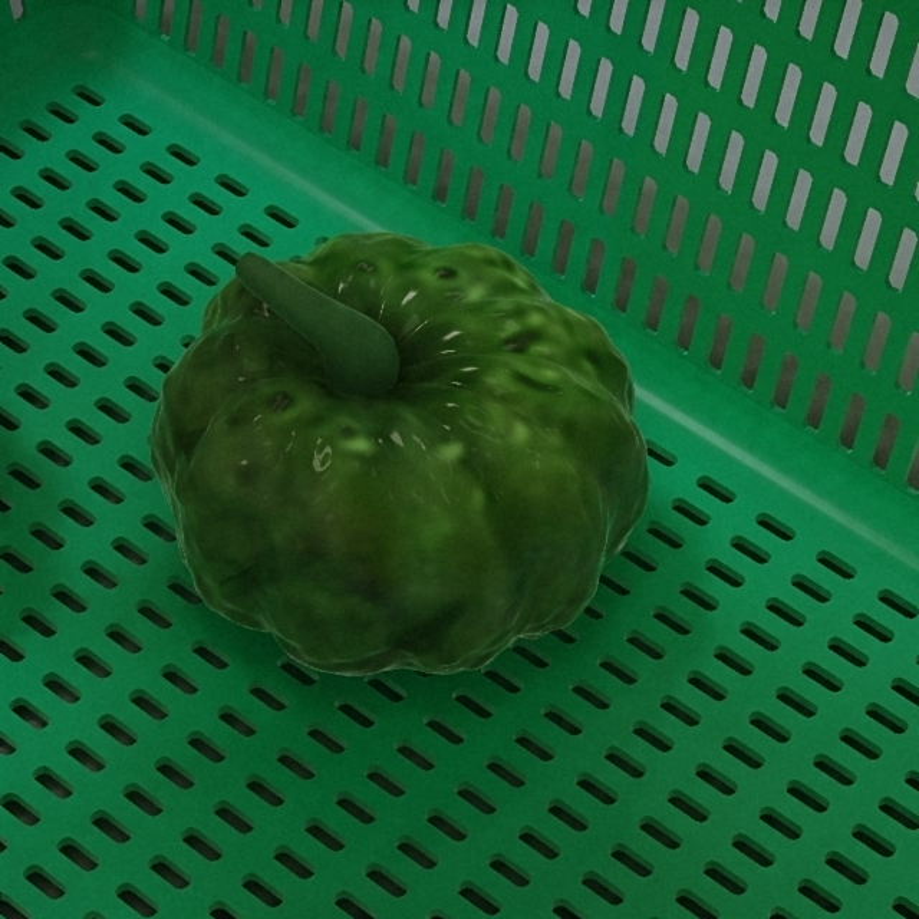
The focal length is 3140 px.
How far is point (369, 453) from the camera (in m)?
0.500
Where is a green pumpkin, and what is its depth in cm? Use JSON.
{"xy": [455, 432], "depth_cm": 50.4}
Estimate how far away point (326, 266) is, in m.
0.529
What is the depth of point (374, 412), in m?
0.507
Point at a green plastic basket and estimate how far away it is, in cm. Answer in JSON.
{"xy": [144, 63], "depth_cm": 63.8}
